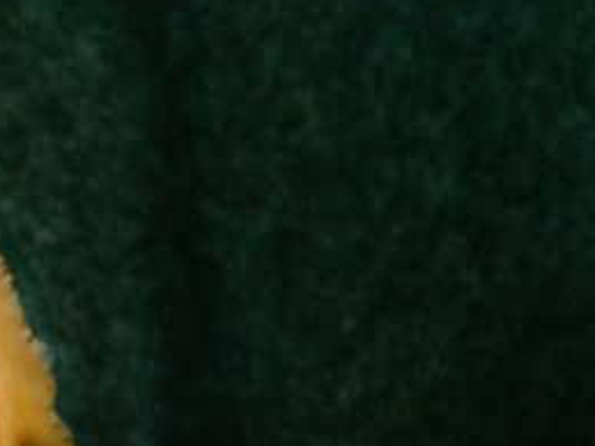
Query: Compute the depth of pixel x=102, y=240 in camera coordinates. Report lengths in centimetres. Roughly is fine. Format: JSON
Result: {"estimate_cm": 7}
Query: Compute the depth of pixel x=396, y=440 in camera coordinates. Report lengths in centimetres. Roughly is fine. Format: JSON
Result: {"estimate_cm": 7}
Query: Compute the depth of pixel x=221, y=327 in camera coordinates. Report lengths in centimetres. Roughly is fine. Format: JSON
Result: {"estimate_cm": 8}
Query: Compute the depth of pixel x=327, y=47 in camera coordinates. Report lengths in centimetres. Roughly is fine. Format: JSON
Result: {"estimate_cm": 7}
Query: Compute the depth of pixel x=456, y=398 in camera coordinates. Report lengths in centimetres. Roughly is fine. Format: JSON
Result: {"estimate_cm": 7}
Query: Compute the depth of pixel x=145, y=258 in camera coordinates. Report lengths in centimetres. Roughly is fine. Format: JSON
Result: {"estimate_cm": 7}
